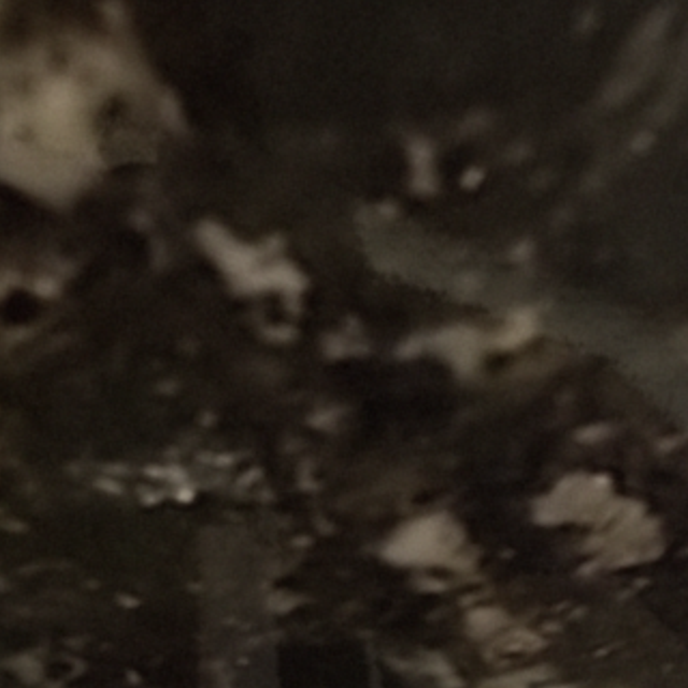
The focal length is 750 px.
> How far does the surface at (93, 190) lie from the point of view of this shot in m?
about 0.065 m
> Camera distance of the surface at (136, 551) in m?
about 0.081 m
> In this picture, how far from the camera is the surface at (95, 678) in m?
about 0.089 m
